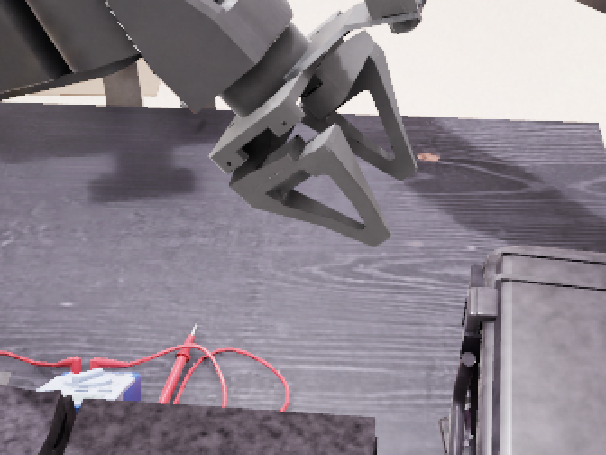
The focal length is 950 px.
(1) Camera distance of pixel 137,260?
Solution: 95.3 centimeters
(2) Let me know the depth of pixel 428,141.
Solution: 110.5 centimeters
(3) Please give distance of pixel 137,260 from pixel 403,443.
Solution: 33.5 centimeters
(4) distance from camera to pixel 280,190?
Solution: 51.6 centimeters
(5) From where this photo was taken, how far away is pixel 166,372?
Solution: 84.2 centimeters
